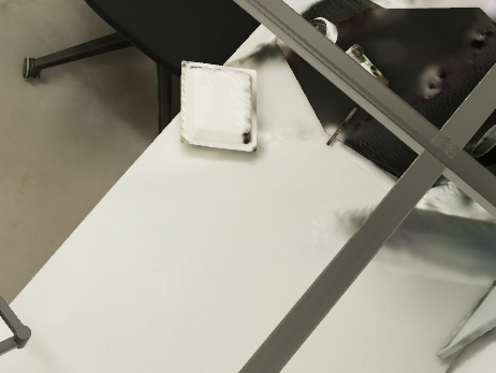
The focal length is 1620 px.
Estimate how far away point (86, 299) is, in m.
3.319
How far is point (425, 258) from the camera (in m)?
3.505
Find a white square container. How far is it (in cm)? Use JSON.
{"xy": [229, 101], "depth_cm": 349.6}
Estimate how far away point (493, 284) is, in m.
3.485
